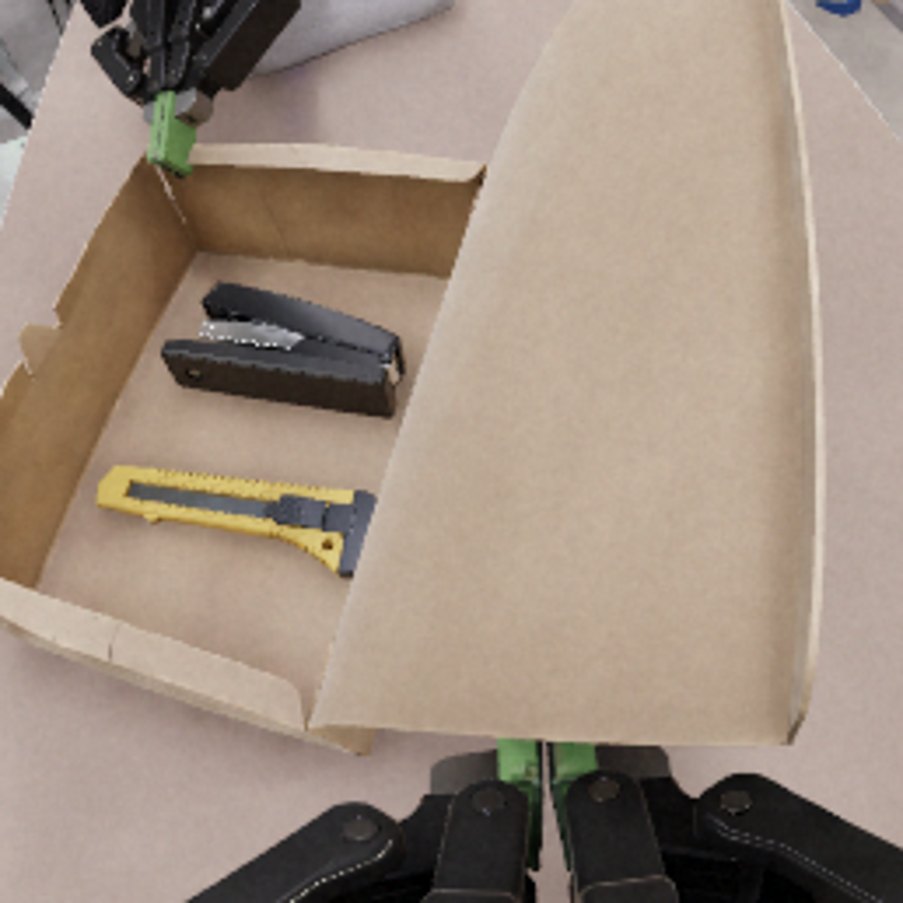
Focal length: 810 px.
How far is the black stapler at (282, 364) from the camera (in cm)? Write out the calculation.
Actual span ≈ 5.1 cm
Edges: (276, 401), (293, 298)
Span in pixels = √((293 - 276)² + (401 - 298)²) = 104 px
Depth = focal length · actual span / span in pixels = 810 · 5.1 / 104 = 39.7 cm
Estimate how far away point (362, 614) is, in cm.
19.6
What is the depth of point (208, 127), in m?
0.52
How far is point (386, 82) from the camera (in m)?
0.53
